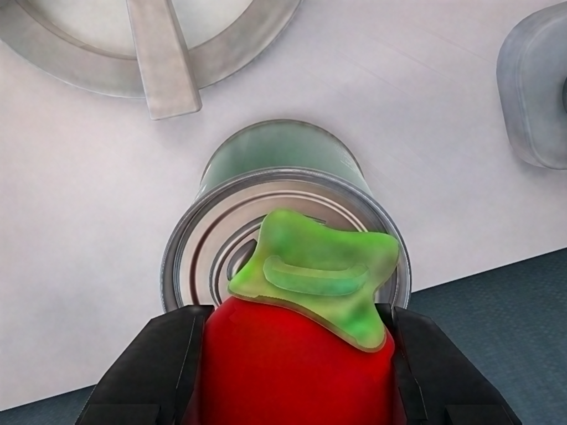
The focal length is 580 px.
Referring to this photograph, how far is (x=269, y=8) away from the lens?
0.658ft

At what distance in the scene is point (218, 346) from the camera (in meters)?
0.11

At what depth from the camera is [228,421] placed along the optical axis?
0.347 ft

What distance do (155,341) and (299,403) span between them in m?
0.03

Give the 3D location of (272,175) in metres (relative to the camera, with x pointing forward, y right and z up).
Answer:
(0.153, -0.003, 0.010)

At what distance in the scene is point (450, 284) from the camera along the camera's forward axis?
0.28 meters

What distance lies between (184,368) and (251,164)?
0.234ft

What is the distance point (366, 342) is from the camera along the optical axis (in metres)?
0.11

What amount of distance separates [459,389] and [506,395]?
0.365 feet

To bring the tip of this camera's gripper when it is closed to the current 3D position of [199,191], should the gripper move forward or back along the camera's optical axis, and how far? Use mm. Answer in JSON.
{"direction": "forward", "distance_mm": 50}

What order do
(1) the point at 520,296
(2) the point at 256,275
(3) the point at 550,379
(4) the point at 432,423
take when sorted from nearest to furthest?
(4) the point at 432,423, (2) the point at 256,275, (3) the point at 550,379, (1) the point at 520,296

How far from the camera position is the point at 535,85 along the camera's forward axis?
20.6cm

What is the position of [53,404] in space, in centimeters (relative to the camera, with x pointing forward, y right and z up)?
(27.7, -10.9, -9.1)

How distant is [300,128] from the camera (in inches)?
8.30

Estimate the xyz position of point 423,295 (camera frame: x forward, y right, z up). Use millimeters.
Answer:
(278, 67, -39)

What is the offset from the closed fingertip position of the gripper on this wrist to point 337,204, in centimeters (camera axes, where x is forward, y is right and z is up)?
(2.3, 1.2, 3.5)

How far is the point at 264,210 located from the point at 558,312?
14.7 centimetres

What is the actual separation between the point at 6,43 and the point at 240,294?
0.14 meters

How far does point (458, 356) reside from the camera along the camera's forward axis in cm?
11.3

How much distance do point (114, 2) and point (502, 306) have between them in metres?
0.20

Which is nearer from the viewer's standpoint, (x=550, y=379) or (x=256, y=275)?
(x=256, y=275)

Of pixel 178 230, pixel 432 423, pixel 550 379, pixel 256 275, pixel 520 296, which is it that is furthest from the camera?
pixel 520 296

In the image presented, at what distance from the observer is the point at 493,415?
0.309 ft

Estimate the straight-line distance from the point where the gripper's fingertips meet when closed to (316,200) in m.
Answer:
0.04

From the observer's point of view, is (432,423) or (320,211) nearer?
(432,423)

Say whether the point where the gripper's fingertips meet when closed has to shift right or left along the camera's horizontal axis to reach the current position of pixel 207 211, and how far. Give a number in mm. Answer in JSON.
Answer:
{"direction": "left", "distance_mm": 23}

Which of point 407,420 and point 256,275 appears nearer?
point 407,420
